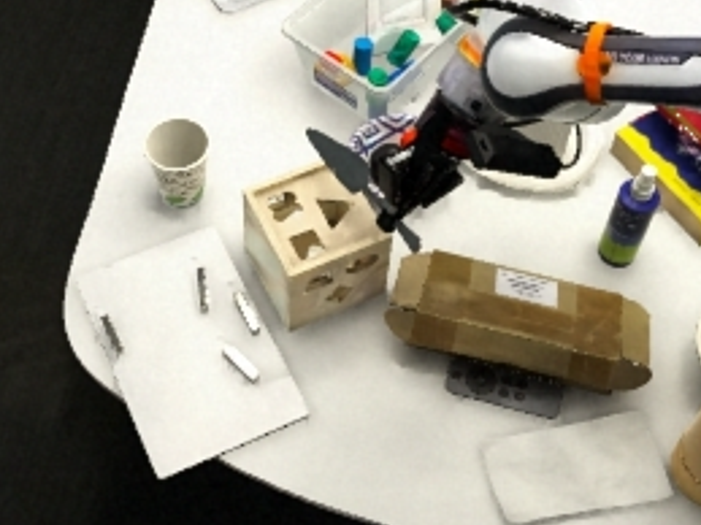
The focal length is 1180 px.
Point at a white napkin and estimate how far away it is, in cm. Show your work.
Location: (553, 466)
Edges: (493, 485), (657, 453)
Apparent size = sqrt((657 - 493)^2 + (485 - 453)^2) = 167 px
True size: about 20.3 cm
Depth = focal length * true size / apparent size = 1180 * 20.3 / 167 = 143.4 cm
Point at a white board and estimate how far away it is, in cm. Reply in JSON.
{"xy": [171, 420], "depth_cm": 144.6}
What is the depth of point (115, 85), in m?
2.78
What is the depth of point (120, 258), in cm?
159.3
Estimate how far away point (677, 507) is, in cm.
137.6
